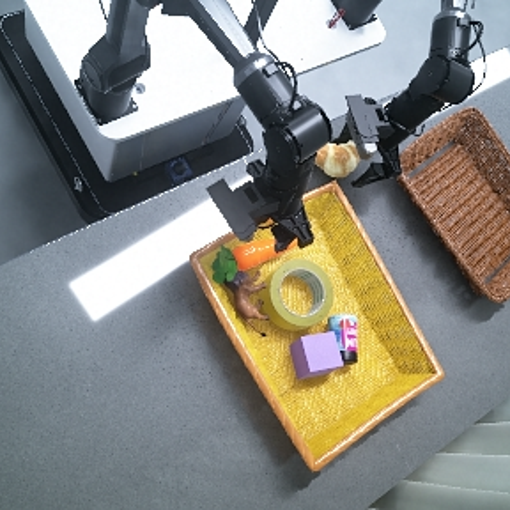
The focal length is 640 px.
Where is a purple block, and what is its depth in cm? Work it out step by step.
Location: (303, 351)
Edge pixels: (292, 360), (339, 349)
Apparent size = sqrt((339 - 292)^2 + (360 - 349)^2) = 48 px
Real size: about 7.7 cm
Distance from the camera = focal length * real size / apparent size = 640 * 7.7 / 48 = 102.7 cm
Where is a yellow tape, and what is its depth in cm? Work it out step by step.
Location: (277, 277)
Edge pixels: (268, 314), (327, 275)
Apparent size = sqrt((327 - 268)^2 + (314 - 275)^2) = 71 px
Real size: about 11.5 cm
Distance from the camera = focal length * real size / apparent size = 640 * 11.5 / 71 = 103.7 cm
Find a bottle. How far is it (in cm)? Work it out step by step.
Location: (344, 326)
Edge pixels: (342, 313), (342, 350)
Apparent size = 350 - 313 = 37 px
Real size: about 5.7 cm
Distance from the camera = focal length * real size / apparent size = 640 * 5.7 / 37 = 98.6 cm
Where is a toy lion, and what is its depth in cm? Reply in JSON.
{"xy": [245, 312], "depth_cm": 98.3}
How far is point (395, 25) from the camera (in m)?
2.411
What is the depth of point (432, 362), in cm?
101.9
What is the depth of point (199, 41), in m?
1.238
